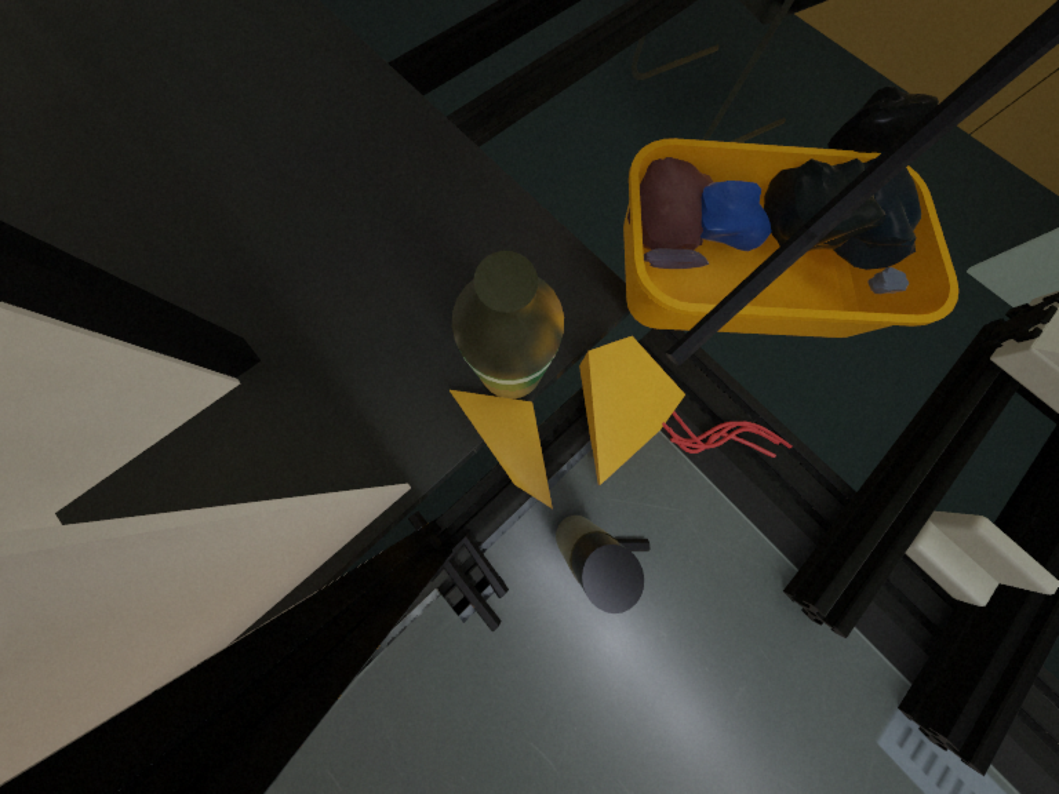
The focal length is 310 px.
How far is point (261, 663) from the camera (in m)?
0.079
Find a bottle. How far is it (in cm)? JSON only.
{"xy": [527, 328], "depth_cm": 13.7}
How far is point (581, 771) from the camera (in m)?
0.224
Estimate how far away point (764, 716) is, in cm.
23.6
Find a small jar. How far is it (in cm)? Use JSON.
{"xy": [575, 536], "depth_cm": 19.9}
